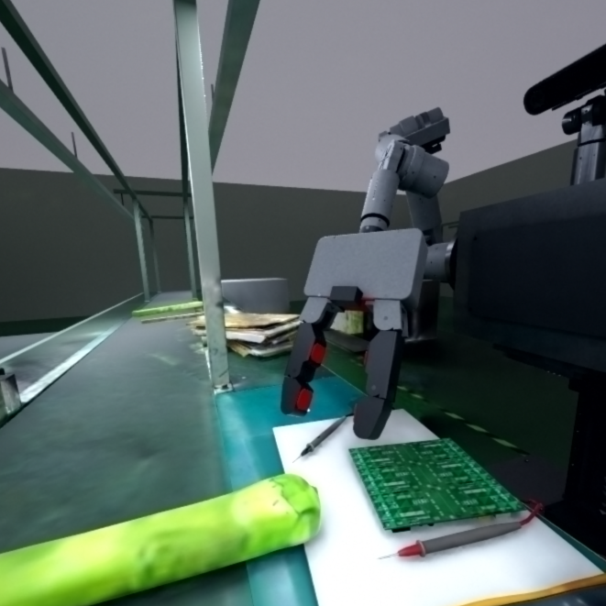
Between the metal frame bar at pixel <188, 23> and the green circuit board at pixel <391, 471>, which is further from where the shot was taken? the metal frame bar
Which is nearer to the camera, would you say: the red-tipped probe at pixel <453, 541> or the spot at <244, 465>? The red-tipped probe at pixel <453, 541>, it seems.
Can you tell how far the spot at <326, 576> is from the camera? Depth: 232 mm.
